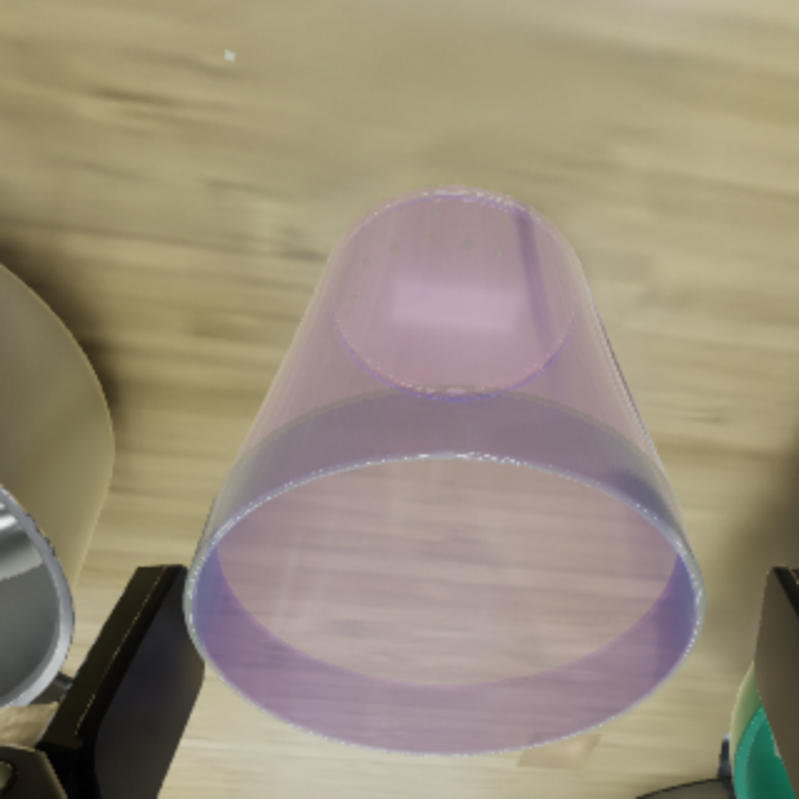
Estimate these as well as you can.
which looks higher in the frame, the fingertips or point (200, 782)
The fingertips
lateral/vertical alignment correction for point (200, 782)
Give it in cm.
Left 10.6 cm and down 17.9 cm
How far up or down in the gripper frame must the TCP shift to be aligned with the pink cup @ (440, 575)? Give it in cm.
Down 1.8 cm
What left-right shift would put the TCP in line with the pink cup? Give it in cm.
Left 0.8 cm
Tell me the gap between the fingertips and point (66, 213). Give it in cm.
10.7 cm
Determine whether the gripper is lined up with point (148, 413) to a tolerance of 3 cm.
No
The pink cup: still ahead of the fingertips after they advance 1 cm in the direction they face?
Yes
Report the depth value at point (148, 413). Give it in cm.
21.5 cm
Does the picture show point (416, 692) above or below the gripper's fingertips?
Below
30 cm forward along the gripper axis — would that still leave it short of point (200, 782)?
No
